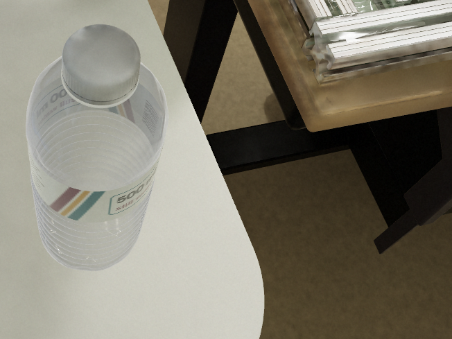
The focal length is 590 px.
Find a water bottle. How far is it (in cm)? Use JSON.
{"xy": [105, 167], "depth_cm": 24.0}
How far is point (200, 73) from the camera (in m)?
0.807
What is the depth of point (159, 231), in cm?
39.1
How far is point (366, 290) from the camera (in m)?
1.164
